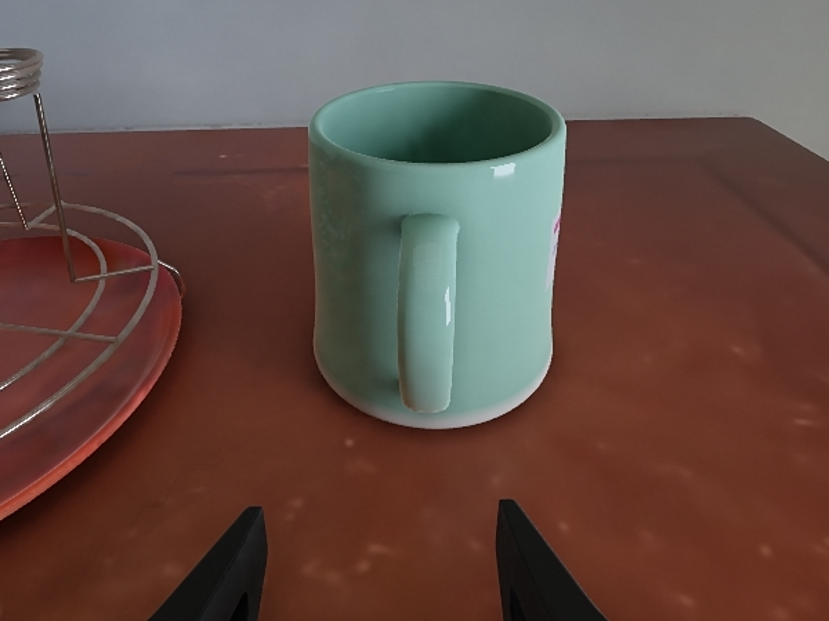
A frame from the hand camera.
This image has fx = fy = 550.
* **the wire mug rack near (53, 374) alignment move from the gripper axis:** 133 millimetres left and 33 millimetres down
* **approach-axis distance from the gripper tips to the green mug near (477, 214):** 62 millimetres
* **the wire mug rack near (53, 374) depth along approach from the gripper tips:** 96 millimetres
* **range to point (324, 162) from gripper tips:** 99 millimetres
